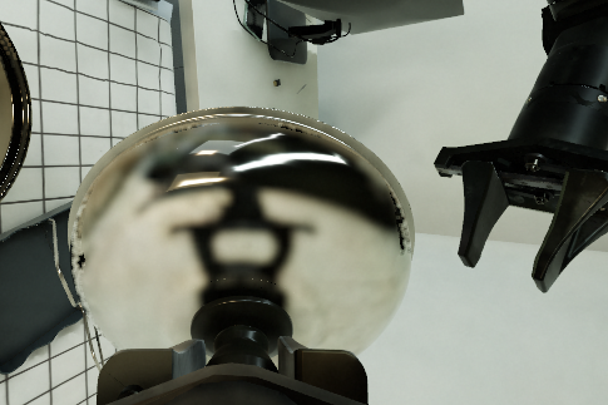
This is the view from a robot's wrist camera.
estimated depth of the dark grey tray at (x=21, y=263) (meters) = 0.404
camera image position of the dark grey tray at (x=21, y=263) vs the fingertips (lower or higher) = higher
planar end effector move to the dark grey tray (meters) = left: 0.257, up: 0.020
